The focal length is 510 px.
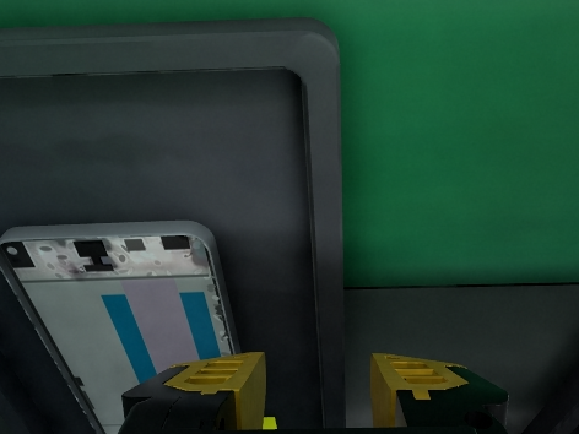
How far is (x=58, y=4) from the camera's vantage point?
0.144 metres

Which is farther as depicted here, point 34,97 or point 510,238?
point 510,238

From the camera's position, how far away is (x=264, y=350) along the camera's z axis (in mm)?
220

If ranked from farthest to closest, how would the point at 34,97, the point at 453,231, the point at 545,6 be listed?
the point at 453,231 > the point at 34,97 > the point at 545,6

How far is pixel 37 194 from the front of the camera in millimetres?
177

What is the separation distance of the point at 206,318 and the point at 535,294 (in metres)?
0.132

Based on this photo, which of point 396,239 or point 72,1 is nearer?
point 72,1

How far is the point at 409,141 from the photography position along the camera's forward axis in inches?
6.36

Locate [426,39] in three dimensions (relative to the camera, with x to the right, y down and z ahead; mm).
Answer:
(39, -50, 142)

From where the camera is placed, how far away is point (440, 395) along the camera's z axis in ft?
0.372

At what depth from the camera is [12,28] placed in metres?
0.146

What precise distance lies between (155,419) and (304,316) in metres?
0.110

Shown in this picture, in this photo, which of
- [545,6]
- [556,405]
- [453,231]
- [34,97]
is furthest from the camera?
[556,405]

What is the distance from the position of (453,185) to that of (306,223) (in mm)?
52

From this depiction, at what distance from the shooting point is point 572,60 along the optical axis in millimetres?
143

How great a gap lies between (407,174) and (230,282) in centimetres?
7.9

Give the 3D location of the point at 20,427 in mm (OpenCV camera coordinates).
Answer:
(-126, 99, 247)

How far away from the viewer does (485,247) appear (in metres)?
0.186

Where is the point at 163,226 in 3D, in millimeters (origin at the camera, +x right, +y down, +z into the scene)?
(-43, 3, 177)

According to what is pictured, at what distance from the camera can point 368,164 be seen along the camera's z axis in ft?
0.550

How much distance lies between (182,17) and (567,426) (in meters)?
0.235

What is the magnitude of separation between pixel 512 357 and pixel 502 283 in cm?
4.6

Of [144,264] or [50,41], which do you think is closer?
[50,41]
